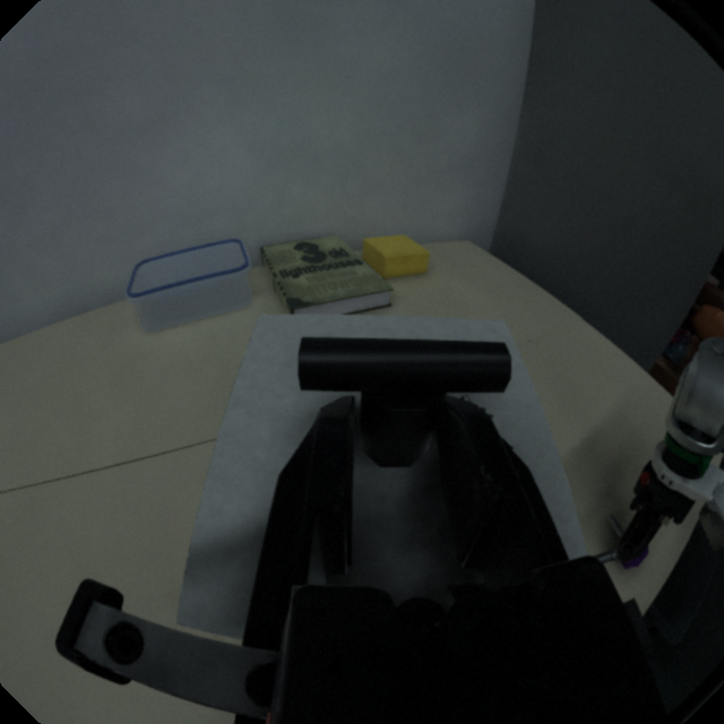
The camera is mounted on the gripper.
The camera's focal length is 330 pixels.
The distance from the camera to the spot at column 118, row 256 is 51.1 cm.
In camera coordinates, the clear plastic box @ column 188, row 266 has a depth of 47.0 cm.
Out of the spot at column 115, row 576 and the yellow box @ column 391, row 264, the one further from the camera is the yellow box @ column 391, row 264.
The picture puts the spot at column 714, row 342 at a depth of 16.8 cm.
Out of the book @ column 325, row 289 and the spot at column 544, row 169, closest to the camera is the book @ column 325, row 289.
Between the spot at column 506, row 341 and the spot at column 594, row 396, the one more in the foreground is the spot at column 506, row 341.
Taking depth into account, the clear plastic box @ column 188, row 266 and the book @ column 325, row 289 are 22.8 cm apart.
